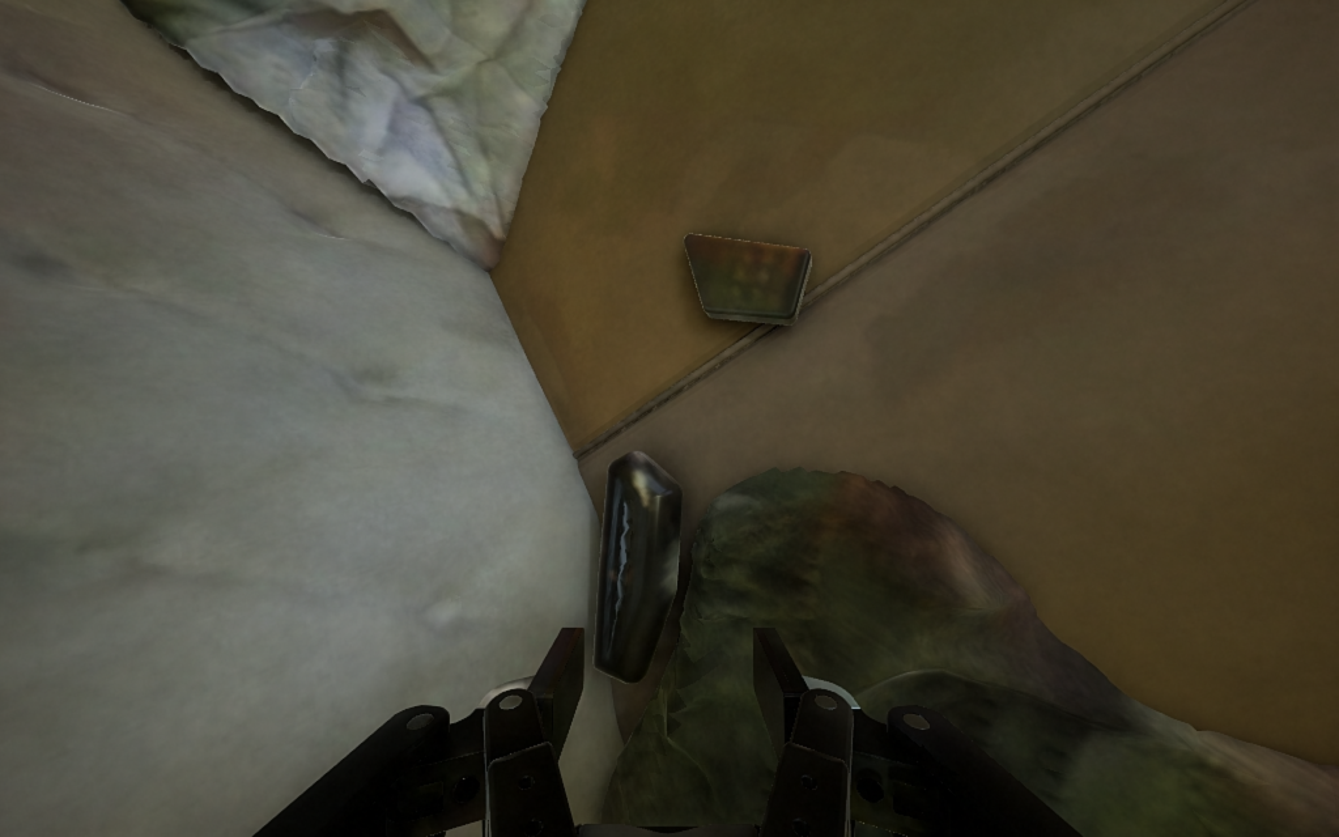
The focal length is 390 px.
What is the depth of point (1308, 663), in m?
0.163
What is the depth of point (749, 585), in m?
0.231
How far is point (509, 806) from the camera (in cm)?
6.4
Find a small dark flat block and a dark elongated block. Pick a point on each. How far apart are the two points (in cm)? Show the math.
Small dark flat block: pixel (745, 268), depth ≈ 26.1 cm
Dark elongated block: pixel (630, 510), depth ≈ 24.4 cm
Offset across the image ≈ 17.4 cm
Depth offset = 26.1 - 24.4 = 1.7 cm
Total distance = sqrt(offset across the image^2 + depth offset^2) = sqrt(17.4^2 + 1.7^2) = 17.5 cm
